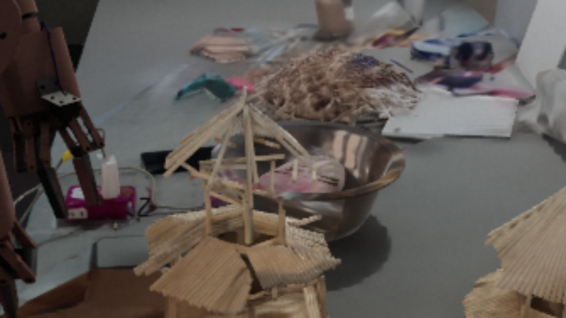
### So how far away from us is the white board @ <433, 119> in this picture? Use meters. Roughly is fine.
1.7 metres

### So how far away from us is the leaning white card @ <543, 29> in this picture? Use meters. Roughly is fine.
1.9 metres

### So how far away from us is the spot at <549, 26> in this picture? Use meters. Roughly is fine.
1.8 metres

